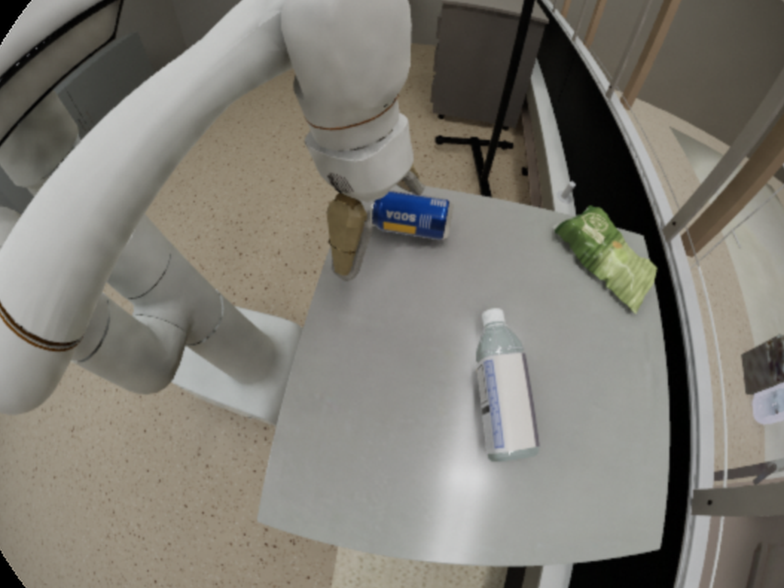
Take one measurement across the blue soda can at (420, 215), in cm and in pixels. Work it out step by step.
True span ≈ 12.2 cm
Edge pixels: (370, 207), (450, 221)
Apparent span = √((450 - 370)² + (221 - 207)²) = 81 px
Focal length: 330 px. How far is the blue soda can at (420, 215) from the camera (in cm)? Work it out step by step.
Distance from the camera = focal length · true span / apparent span = 330 · 12.2 / 81 = 49.7 cm
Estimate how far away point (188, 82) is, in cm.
13.6
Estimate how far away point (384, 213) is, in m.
0.49
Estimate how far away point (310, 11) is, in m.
0.13
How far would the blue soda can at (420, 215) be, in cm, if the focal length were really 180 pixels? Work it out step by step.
Distance from the camera = focal length · true span / apparent span = 180 · 12.2 / 81 = 27.1 cm
